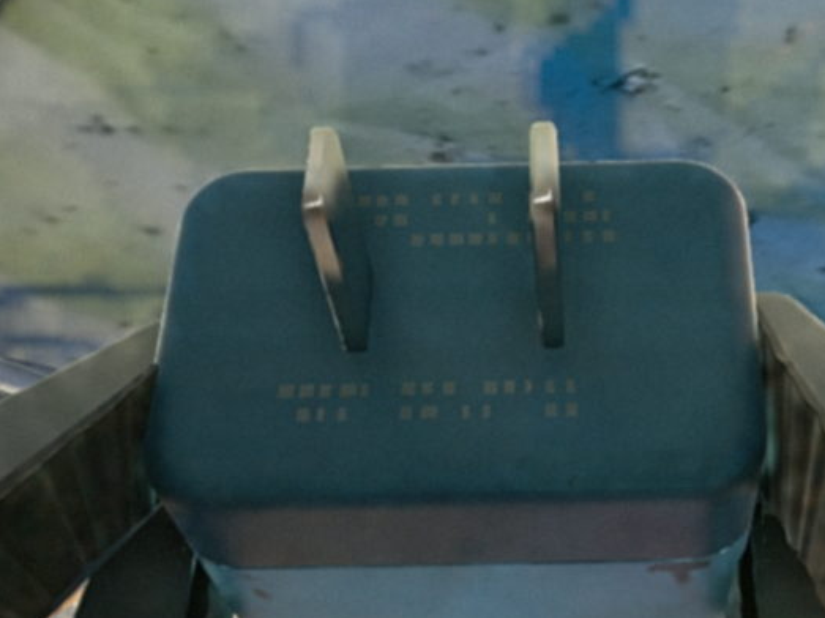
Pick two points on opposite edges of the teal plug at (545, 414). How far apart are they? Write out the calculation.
Actual size: about 3.9 cm
Edges: (150, 413), (764, 416)
Size in the image = sqrt((764 - 150)^2 + (416 - 413)^2) = 614 px
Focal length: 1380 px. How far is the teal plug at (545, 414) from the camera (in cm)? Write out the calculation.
Depth = focal length * actual size / size in the image = 1380 * 3.9 / 614 = 8.8 cm
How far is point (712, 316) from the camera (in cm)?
9.0
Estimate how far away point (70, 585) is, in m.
0.075
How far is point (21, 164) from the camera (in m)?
0.175
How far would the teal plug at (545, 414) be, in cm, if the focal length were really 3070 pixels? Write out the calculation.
Depth = focal length * actual size / size in the image = 3070 * 3.9 / 614 = 19.5 cm
